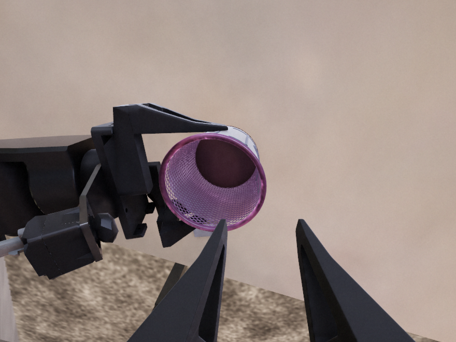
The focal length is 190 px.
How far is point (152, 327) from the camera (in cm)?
6.1
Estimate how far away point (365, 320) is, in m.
0.062
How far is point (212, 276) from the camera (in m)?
0.086
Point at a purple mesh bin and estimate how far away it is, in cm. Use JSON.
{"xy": [226, 158], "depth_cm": 24.5}
